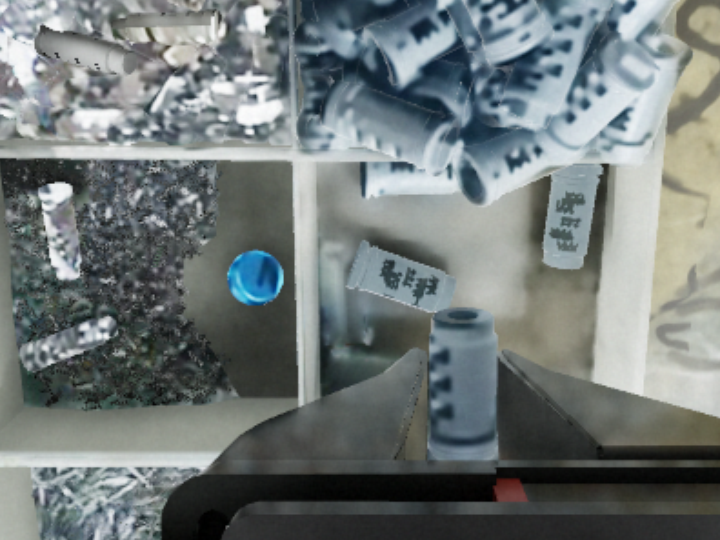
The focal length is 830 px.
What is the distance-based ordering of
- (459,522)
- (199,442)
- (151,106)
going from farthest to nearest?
1. (199,442)
2. (151,106)
3. (459,522)

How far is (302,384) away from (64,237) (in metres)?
0.079

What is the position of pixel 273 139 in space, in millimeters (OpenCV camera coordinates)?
(-22, -33, 211)

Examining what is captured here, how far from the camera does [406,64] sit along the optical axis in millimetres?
183

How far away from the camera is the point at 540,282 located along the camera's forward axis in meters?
0.250

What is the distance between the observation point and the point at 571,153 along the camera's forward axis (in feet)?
0.607

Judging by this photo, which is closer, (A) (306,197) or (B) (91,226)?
(A) (306,197)

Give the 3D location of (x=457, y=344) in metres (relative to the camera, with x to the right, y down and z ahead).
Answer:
(0.018, 0.013, 0.149)

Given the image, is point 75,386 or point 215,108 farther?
point 75,386

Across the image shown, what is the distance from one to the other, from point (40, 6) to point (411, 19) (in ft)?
0.317

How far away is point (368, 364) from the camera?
0.260 metres

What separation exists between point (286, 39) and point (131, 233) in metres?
0.077

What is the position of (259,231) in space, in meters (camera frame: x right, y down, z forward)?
(-0.030, -0.011, 0.250)

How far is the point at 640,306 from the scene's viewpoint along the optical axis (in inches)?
8.23

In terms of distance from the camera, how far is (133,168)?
9.40 inches

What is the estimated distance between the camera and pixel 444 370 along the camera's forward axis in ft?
0.495

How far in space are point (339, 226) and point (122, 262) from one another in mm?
65

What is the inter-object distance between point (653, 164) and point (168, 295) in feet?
0.470

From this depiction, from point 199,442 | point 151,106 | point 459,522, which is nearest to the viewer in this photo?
point 459,522

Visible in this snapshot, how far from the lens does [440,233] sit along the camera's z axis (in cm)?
24.7

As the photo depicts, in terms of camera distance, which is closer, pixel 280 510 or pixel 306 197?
pixel 280 510

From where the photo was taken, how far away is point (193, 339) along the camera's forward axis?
257mm

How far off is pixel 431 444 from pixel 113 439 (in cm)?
11.6
